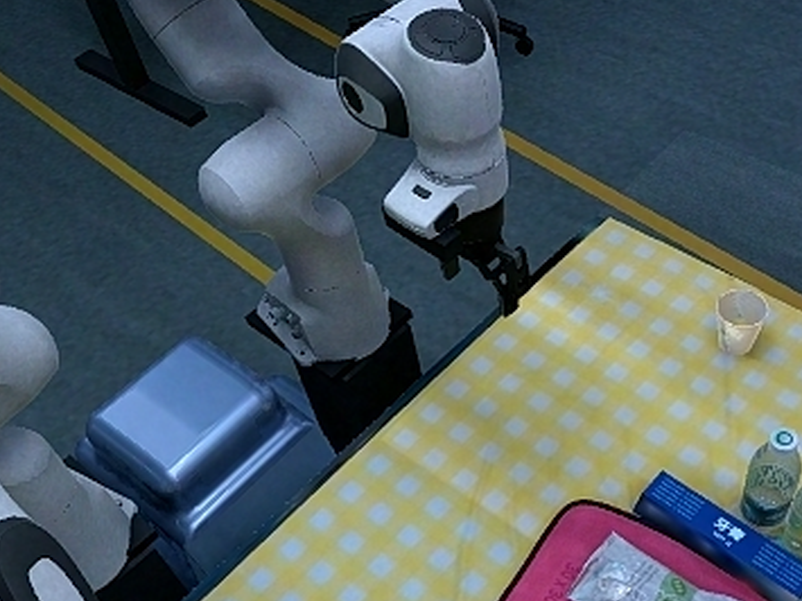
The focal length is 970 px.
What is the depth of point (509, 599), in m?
1.224
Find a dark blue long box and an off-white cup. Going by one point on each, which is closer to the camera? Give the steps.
Dark blue long box: at (778, 577), depth ≈ 117.5 cm
Off-white cup: at (746, 303), depth ≈ 142.5 cm
Comparison: 117.5 < 142.5
Answer: dark blue long box
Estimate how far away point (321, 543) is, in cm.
129.7
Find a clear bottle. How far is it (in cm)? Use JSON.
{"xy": [764, 471], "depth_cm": 114.5}
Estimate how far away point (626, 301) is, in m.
1.514
